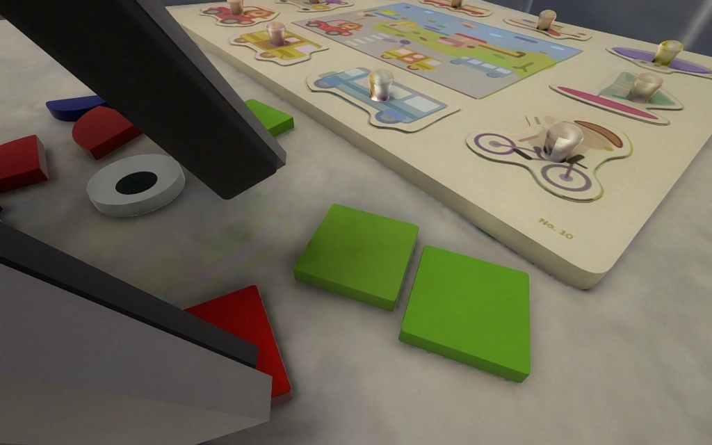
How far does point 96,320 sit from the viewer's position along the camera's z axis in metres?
0.022

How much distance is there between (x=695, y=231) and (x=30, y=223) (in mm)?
191

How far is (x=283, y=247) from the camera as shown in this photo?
0.088m

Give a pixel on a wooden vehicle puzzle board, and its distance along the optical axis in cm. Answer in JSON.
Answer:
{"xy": [522, 65], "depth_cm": 17.3}

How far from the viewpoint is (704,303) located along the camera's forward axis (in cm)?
7.9

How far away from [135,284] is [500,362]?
0.271 feet

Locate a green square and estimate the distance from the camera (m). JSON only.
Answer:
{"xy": [489, 319], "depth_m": 0.069}

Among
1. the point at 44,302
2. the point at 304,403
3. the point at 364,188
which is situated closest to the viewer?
the point at 44,302

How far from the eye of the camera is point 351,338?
0.070m

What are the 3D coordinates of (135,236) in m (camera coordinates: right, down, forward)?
(-0.060, 0.004, 0.089)

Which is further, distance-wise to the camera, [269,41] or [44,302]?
[269,41]

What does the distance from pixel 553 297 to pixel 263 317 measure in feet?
0.221

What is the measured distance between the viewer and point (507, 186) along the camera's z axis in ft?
0.322

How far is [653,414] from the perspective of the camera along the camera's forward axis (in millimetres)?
61

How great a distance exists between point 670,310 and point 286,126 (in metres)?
0.127

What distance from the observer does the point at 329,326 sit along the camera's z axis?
0.237 ft

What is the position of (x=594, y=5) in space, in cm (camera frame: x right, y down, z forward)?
(19.0, -17.3, 26.2)

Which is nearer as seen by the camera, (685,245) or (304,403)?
(304,403)

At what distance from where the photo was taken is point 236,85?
161mm
